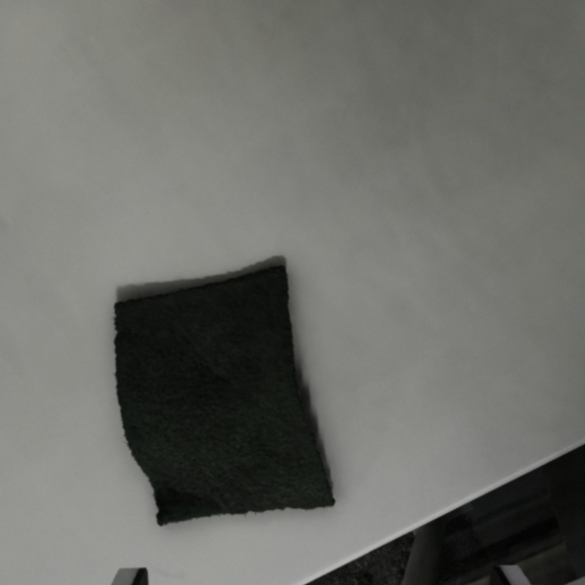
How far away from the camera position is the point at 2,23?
46.9 centimetres

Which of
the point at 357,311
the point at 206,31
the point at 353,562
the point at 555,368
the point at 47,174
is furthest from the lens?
the point at 353,562

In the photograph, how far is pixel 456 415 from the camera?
386mm

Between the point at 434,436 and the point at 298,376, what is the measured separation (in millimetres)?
87

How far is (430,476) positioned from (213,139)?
0.243m

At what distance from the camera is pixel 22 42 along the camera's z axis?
1.525 feet

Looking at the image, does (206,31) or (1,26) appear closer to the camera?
(206,31)

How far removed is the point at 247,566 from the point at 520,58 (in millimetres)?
341

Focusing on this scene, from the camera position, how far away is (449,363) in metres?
0.387

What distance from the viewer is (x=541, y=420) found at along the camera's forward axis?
14.71 inches

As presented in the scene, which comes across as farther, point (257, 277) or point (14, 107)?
point (14, 107)

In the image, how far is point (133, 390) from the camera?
1.364ft

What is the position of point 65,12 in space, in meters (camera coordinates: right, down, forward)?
(-0.152, -0.187, 0.456)

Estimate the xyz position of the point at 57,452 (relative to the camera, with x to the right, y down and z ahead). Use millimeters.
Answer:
(-158, 108, 457)

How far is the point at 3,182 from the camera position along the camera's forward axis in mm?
469

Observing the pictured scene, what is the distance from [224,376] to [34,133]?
21.7 centimetres

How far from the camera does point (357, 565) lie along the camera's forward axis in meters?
1.310
